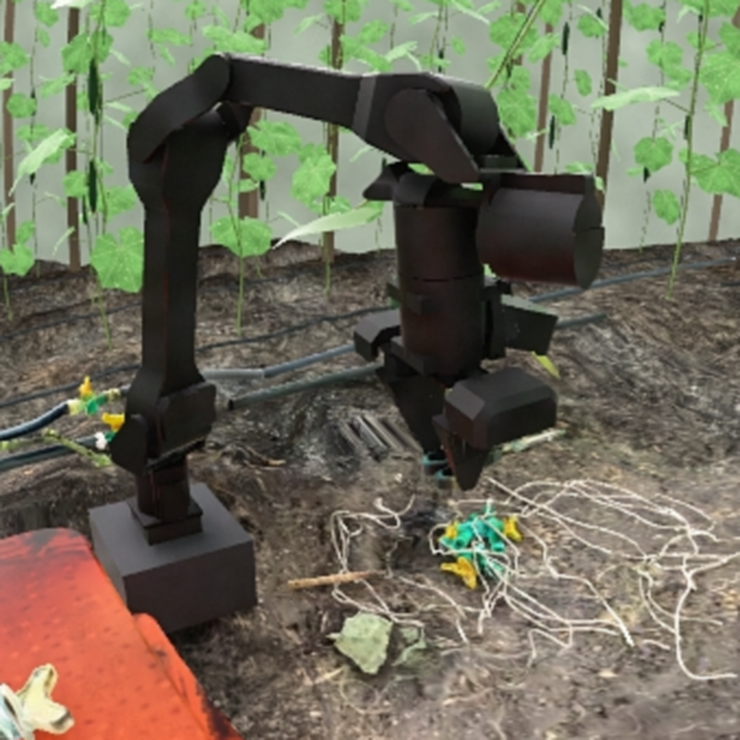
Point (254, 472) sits 95 cm from the camera.
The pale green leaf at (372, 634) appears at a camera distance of 71 cm.
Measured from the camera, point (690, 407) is 129 cm away.
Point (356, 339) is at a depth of 56 cm.
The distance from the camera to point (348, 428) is 104 cm.
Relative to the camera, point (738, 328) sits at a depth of 168 cm.
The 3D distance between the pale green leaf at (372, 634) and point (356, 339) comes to 34 cm.
